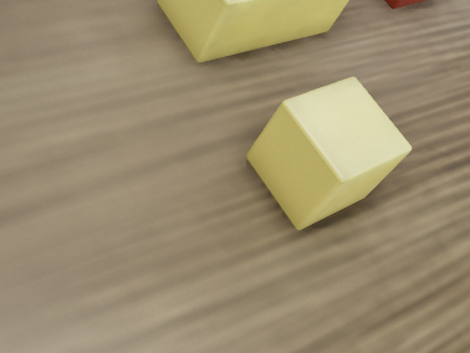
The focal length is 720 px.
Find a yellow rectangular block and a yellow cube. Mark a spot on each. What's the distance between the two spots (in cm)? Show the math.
Yellow rectangular block: pixel (223, 6), depth ≈ 21.3 cm
Yellow cube: pixel (341, 160), depth ≈ 18.9 cm
Difference in the image plane ≈ 5.4 cm
Depth difference = 21.3 − 18.9 = 2.4 cm
Straight-line distance = √(difference in the image plane² + depth difference²) = √(5.4² + 2.4²) = 5.9 cm
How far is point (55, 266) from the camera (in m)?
0.175
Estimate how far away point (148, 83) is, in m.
0.220
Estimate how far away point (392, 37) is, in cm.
27.6
